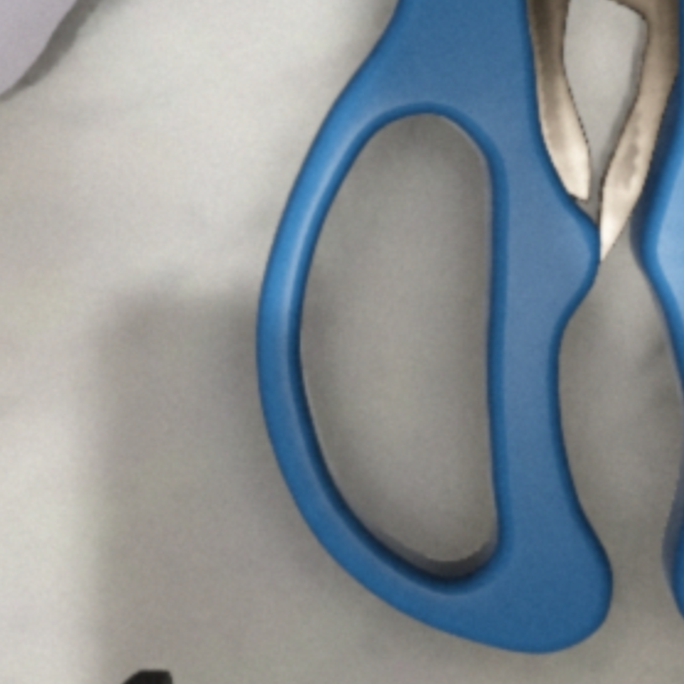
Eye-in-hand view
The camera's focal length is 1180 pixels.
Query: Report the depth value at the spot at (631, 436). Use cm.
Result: Roughly 17.6 cm.
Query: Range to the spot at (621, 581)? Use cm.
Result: Roughly 17.9 cm.
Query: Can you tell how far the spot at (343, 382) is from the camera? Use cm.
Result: Roughly 17.9 cm.
